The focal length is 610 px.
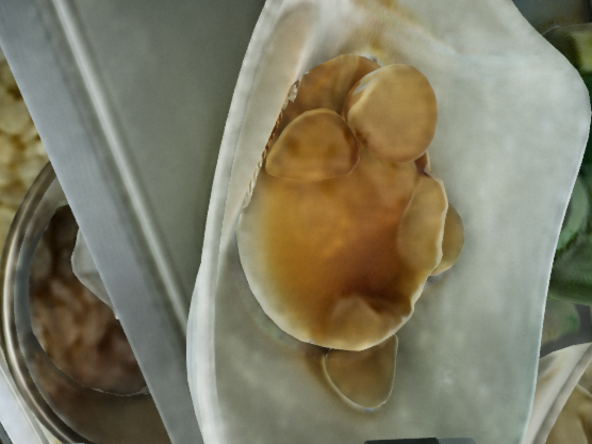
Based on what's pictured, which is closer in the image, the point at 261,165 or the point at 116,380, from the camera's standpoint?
the point at 261,165

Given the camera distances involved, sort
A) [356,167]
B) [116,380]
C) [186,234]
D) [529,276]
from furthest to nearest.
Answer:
[116,380], [529,276], [356,167], [186,234]

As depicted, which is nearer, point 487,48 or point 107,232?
point 107,232

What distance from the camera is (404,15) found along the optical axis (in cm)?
17.6

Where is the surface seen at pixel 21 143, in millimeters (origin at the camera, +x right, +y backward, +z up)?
(-159, -354, 46)

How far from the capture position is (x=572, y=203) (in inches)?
9.37

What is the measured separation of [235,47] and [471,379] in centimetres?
13.5

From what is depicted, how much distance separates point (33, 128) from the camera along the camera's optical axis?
0.36 metres

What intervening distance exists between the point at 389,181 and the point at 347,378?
0.06 meters

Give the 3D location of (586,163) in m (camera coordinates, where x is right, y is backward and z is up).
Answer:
(0.112, -0.231, 0.023)

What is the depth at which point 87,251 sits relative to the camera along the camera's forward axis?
12.27 inches

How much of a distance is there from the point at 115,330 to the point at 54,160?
24.4cm

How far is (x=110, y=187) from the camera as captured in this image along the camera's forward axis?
0.465 ft

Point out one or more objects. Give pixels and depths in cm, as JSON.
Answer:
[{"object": "tan-brown oval food", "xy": [396, 129], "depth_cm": 17.5}]

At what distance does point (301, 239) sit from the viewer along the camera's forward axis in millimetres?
167

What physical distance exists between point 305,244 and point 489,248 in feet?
0.28

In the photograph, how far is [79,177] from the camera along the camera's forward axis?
0.497ft

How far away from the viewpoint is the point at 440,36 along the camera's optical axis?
0.19m
